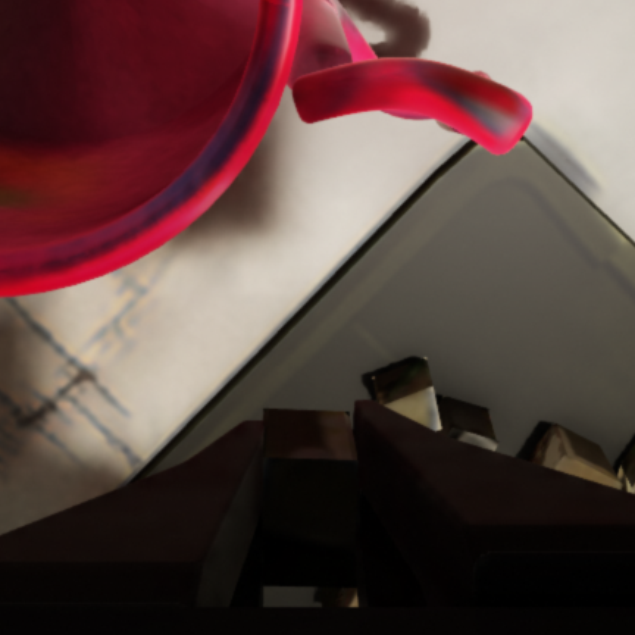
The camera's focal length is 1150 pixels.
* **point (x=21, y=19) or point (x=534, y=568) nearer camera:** point (x=534, y=568)
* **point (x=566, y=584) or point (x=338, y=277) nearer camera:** point (x=566, y=584)
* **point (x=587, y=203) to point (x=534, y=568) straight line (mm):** 203
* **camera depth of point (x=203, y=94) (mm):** 258
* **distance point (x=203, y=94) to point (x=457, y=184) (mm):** 62
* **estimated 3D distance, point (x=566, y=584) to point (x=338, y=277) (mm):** 200
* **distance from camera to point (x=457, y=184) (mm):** 268
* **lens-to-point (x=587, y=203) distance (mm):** 271
